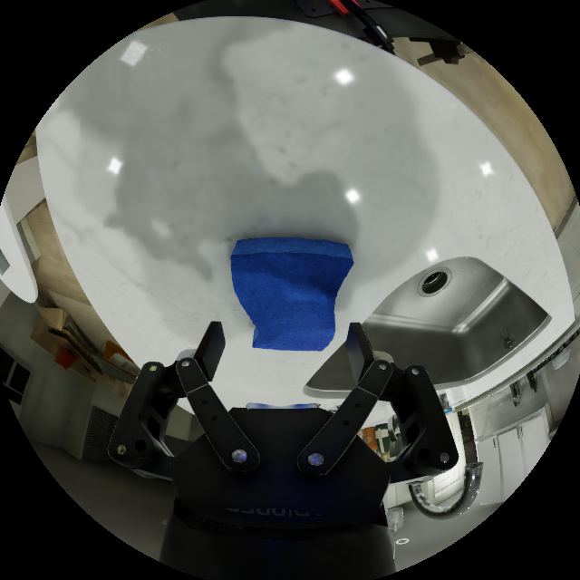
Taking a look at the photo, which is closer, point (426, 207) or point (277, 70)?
point (277, 70)

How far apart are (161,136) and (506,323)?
95.3 cm

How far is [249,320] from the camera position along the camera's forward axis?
0.663ft

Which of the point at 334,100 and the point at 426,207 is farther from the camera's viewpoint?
the point at 426,207

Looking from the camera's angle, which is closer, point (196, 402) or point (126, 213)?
point (196, 402)

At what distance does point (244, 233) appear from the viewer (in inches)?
5.21

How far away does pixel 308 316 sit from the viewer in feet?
0.51

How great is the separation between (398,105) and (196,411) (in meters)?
0.17

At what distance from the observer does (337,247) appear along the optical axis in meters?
0.13

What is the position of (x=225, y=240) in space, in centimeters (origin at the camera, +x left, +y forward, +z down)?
(4.5, 13.6, -3.4)

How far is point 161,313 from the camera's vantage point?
19.9 cm

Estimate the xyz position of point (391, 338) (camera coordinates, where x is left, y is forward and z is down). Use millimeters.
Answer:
(-310, 576, 149)

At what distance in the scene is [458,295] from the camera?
21.02 inches

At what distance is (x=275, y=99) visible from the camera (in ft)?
0.24

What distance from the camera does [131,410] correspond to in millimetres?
62

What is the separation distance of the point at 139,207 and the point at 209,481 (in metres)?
0.16

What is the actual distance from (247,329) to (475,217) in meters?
0.24
